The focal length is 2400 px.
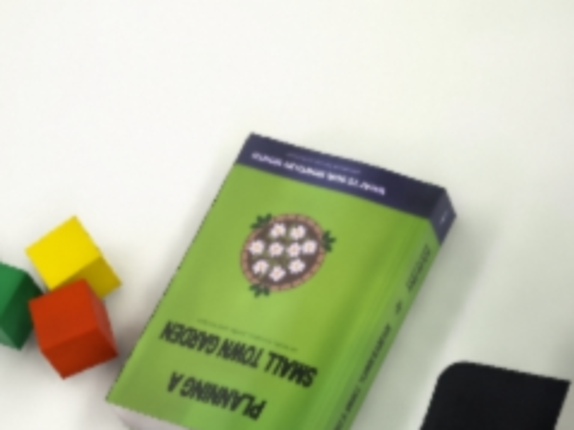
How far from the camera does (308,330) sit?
1.82m

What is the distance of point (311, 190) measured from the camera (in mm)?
1884

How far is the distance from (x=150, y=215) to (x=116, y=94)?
13.2 centimetres

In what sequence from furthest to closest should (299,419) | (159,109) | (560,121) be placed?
(159,109) > (560,121) > (299,419)

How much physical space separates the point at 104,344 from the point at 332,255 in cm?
19.9

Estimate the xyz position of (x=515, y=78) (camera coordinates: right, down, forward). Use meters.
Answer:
(0.184, -0.111, 1.940)

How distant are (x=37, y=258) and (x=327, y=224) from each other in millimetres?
243

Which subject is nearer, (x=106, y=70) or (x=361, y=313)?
(x=361, y=313)

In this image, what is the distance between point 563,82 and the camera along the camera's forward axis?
6.311 feet

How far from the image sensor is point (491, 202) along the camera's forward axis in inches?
74.22

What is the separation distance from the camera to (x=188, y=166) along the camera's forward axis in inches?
78.37

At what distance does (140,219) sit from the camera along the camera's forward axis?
197.7cm

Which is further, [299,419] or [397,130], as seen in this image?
[397,130]

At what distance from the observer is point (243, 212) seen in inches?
74.52

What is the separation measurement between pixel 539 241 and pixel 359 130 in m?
0.19

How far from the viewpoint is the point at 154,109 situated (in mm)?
2033

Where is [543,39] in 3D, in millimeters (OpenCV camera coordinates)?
(209, -143, 1951)
